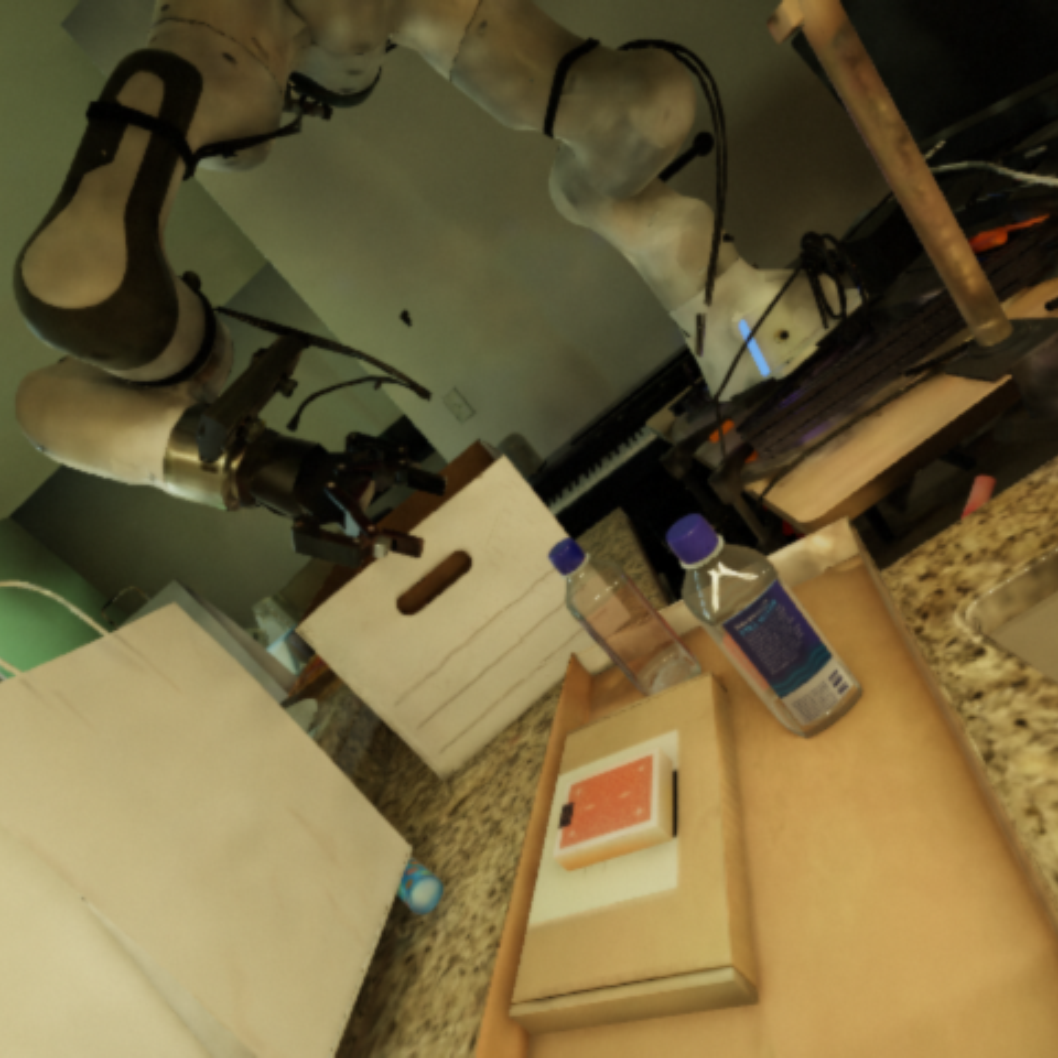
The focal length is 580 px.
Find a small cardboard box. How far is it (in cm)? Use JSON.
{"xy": [616, 918], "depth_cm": 37.1}
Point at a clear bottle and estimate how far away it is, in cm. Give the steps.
Pixel: (660, 646)
Edges: (602, 648), (652, 606)
Size in the image = sqrt((652 - 602)^2 + (648 - 606)^2) = 65 px
Physical size ≈ 5.9 cm
Distance from the camera = focal length * physical size / size in the image = 580 * 5.9 / 65 = 52.6 cm
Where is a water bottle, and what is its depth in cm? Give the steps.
Pixel: (799, 673)
Edges: (731, 664), (804, 606)
Size in the image = sqrt((804 - 731)^2 + (664 - 606)^2) = 93 px
Physical size ≈ 6.3 cm
Distance from the camera = focal length * physical size / size in the image = 580 * 6.3 / 93 = 39.3 cm
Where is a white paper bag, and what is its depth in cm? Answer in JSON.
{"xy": [135, 851], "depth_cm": 37.6}
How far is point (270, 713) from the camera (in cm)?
54.5
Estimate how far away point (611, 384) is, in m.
2.202
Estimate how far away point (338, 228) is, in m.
1.994
